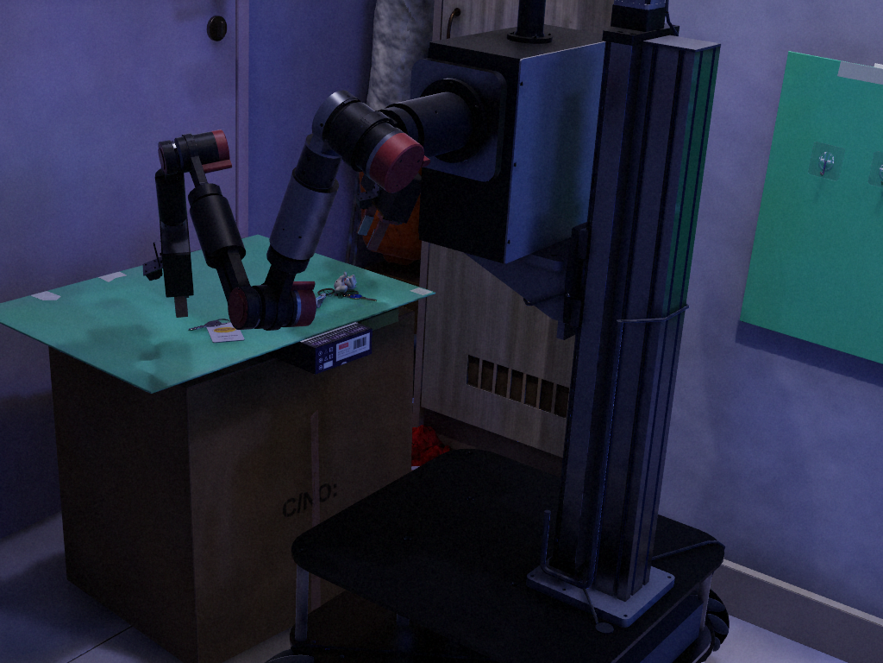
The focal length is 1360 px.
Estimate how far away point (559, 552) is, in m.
2.157
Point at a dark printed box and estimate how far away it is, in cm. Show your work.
Pixel: (322, 350)
Edges: (289, 364), (372, 335)
Size in pixels = sqrt((372 - 289)^2 + (364 - 335)^2) = 88 px
Actual size: about 15.5 cm
Depth = focal length * actual size / size in pixels = 1360 * 15.5 / 88 = 239.5 cm
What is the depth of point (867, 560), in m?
2.521
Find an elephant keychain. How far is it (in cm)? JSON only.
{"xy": [348, 284], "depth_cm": 252.7}
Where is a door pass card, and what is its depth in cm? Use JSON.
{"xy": [226, 330], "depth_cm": 232.5}
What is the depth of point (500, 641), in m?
2.048
